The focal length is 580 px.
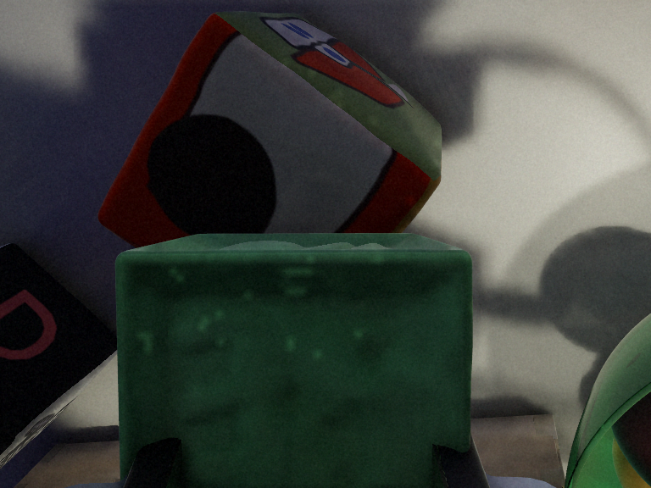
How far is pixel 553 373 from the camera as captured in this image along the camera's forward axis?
0.250 meters

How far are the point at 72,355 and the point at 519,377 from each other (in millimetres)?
205

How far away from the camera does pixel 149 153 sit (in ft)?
0.540

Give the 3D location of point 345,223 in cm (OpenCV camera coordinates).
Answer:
(0.6, -0.6, 16.1)

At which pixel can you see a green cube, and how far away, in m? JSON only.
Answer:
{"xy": [311, 408], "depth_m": 0.091}

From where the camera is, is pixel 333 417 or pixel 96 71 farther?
pixel 96 71

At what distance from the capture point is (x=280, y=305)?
9.0cm

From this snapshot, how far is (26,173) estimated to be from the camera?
28.0 cm

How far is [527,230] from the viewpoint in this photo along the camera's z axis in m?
0.231

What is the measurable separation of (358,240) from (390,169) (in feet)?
0.093

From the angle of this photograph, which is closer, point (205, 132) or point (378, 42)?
point (205, 132)

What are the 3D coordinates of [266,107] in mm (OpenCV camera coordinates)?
(-16, -36, 153)

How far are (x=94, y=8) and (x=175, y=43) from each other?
3.8 centimetres

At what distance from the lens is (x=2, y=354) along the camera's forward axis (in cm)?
24.7

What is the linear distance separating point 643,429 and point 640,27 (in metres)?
0.131

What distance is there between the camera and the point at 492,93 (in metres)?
0.216

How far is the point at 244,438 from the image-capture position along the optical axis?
90mm

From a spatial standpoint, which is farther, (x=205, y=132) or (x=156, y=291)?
(x=205, y=132)
